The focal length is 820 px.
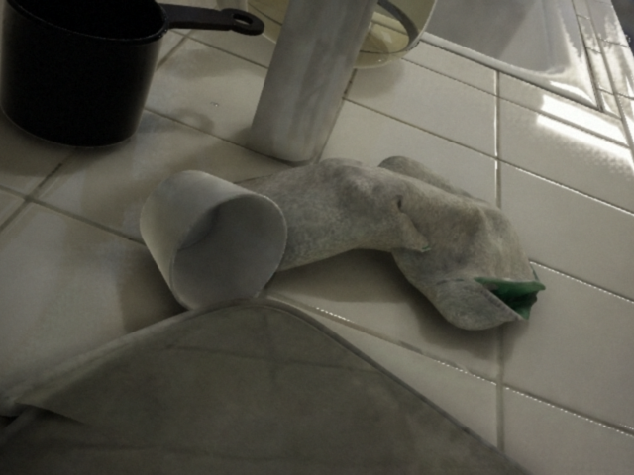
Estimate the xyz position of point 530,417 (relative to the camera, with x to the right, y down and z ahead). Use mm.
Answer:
(92, 77, 355)

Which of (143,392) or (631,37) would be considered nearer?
(143,392)

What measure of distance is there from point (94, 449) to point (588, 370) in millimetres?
244

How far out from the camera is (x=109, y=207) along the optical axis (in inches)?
14.77

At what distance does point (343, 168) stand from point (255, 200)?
59 millimetres

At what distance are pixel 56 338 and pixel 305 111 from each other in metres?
0.195

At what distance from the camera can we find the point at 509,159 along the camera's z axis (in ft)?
1.833

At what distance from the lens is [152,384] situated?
11.13 inches

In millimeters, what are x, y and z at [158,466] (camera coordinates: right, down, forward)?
(-49, 71, 257)

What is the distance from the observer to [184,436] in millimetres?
269

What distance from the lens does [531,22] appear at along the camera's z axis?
959 mm

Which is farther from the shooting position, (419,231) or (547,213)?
(547,213)

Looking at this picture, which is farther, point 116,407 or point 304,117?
point 304,117

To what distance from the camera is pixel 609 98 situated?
731 millimetres

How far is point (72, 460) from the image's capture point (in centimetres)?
24.8

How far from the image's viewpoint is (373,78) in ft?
1.947

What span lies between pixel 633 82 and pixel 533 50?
0.411 feet
